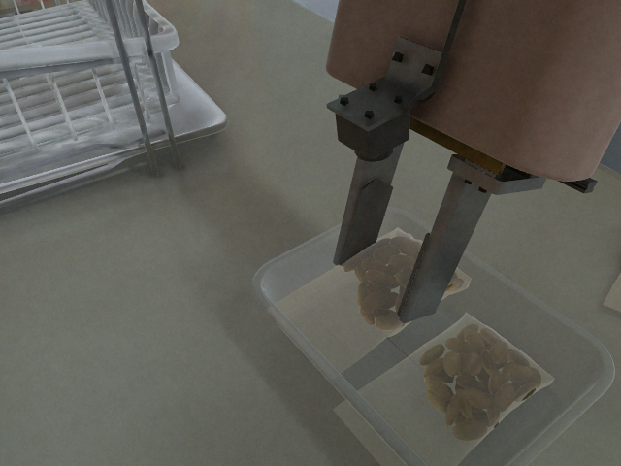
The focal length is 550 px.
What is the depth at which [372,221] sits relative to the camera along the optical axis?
308 millimetres

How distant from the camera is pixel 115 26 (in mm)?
385

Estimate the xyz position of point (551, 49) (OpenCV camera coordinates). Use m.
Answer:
(0.083, -0.064, 0.188)

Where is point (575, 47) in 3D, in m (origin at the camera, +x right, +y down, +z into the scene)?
(0.089, -0.063, 0.183)

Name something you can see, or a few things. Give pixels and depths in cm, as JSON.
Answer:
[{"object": "white dish drying rack", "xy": [137, 38], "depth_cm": 40.5}]

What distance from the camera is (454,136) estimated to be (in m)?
0.23

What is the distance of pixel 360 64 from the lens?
26.1 cm

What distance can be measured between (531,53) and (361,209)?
0.13 m

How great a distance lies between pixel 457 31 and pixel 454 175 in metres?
0.06

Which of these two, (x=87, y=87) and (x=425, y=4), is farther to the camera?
(x=87, y=87)

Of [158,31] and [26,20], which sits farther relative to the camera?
[26,20]

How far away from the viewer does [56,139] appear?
1.426 ft

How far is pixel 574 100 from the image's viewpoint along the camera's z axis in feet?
0.62

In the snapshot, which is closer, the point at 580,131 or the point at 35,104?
the point at 580,131

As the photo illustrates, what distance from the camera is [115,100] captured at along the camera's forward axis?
1.543 feet

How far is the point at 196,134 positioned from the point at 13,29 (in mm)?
330

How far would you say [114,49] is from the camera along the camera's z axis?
0.40 meters

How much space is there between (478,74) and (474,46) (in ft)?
0.04
